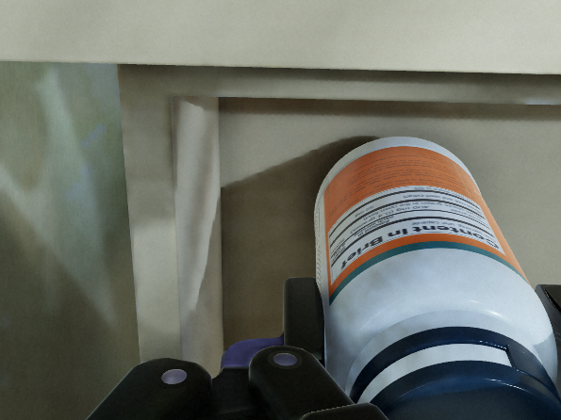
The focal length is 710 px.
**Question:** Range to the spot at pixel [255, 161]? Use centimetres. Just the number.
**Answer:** 22.1

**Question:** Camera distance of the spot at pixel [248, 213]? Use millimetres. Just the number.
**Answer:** 228

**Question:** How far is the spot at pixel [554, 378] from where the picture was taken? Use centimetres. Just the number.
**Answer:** 14.0

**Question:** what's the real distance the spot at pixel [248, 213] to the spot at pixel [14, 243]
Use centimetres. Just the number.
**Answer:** 22.3

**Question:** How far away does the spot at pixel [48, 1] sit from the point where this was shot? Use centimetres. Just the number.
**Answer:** 9.4

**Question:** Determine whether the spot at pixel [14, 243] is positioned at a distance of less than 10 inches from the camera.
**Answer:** no

